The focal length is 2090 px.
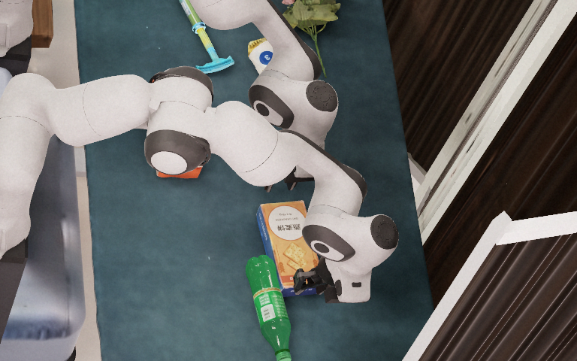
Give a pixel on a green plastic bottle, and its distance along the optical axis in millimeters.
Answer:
(280, 333), 4258 millimeters

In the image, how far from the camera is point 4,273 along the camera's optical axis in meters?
4.312

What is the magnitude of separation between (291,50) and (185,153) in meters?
0.515

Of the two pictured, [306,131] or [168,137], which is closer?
[168,137]

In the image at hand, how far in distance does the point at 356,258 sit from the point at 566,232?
2.127ft

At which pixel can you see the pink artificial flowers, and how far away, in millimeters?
(296, 16), 4699 millimeters

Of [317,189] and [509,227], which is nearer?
[509,227]

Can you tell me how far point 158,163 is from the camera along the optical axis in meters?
3.820

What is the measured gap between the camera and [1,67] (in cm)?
455.4

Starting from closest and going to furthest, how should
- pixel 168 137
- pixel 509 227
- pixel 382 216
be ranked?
pixel 509 227, pixel 168 137, pixel 382 216

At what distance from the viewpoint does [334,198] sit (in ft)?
13.296

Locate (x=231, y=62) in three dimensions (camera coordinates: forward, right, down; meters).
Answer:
(4.621, -0.127, -0.259)

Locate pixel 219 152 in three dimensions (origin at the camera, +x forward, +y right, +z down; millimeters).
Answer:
(3865, -127, -52)

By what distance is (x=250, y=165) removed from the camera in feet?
12.709

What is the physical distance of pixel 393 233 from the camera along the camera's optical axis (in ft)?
13.268

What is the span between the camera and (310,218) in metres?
4.045

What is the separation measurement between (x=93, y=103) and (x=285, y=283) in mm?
703

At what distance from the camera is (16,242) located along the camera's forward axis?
4.236 metres

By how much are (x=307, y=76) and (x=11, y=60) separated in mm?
709
